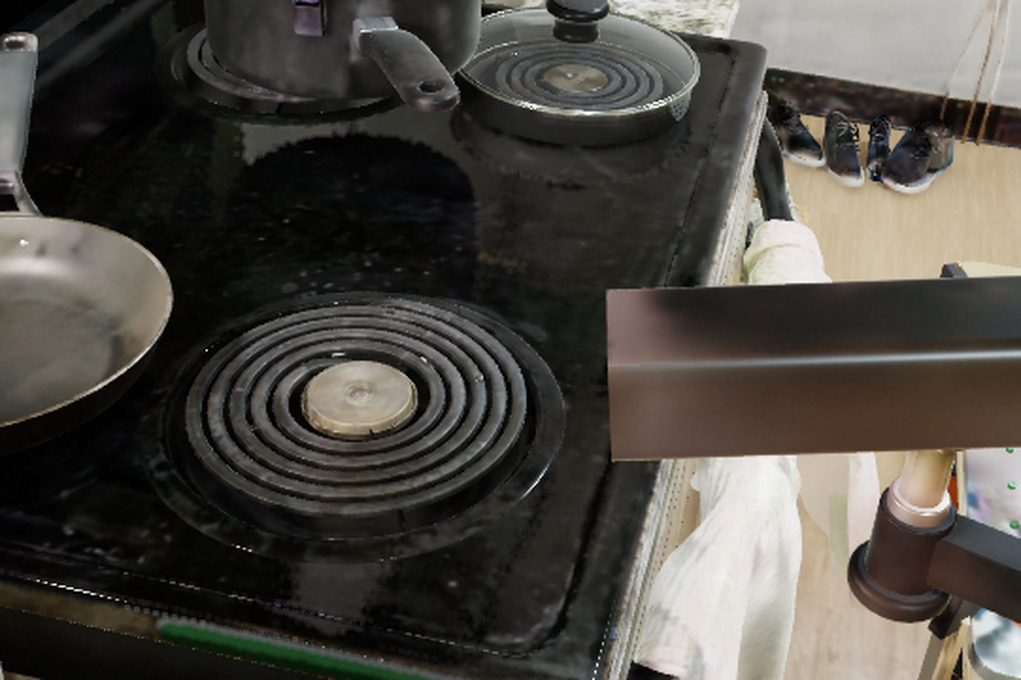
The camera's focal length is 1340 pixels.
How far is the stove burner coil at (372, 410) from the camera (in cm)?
76.6
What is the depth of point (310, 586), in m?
0.66
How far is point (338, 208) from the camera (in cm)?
95.0
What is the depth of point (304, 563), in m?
0.67
